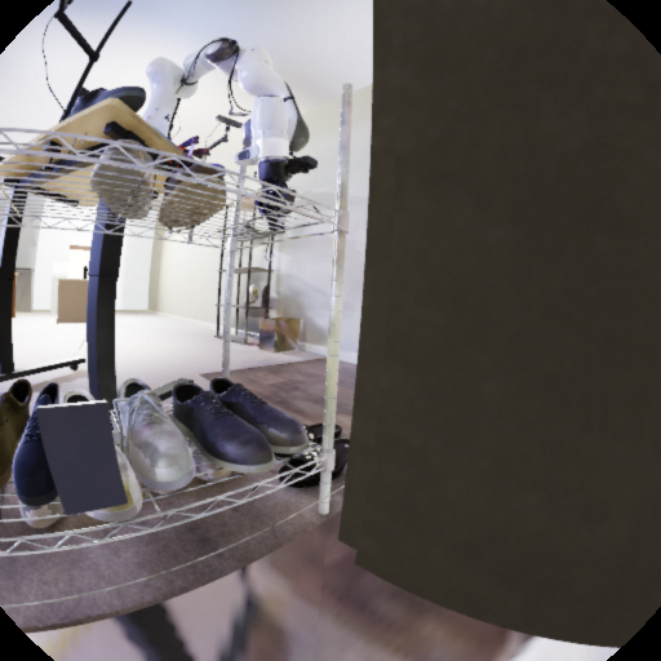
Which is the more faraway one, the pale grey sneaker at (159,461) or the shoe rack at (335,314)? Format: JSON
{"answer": "shoe rack"}
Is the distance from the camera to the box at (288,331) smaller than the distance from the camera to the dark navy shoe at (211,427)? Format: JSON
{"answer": false}
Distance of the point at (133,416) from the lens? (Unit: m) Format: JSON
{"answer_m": 0.397}
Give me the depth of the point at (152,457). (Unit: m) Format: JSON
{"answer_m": 0.332}
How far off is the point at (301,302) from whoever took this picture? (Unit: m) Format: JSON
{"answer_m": 2.613}
